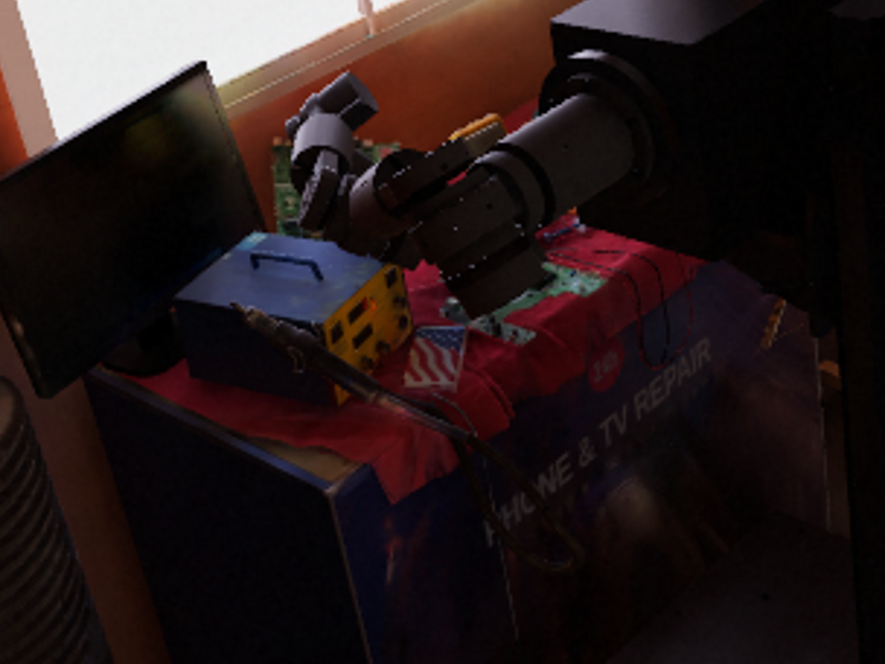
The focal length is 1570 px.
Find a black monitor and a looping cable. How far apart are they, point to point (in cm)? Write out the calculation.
Black monitor: pixel (36, 237), depth ≈ 207.3 cm
Looping cable: pixel (441, 420), depth ≈ 195.7 cm
Gap across the image ≈ 57.4 cm
Depth gap = 207.3 − 195.7 = 11.6 cm
Total distance = √(gap across the image² + depth gap²) = √(57.4² + 11.6²) = 58.6 cm
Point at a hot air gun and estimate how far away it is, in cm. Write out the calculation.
Position in the image: (356, 380)
Edge pixels: (230, 300), (374, 397)
Size in the image = √((374 − 230)² + (397 − 300)²) = 174 px
Real size ≈ 22.2 cm
Depth = focal length × real size / size in the image = 1570 × 22.2 / 174 = 200.3 cm
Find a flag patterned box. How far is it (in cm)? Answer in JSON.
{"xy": [426, 359], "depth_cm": 209.2}
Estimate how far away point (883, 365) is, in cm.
162.2
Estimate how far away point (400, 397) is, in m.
2.015
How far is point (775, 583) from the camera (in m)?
2.170
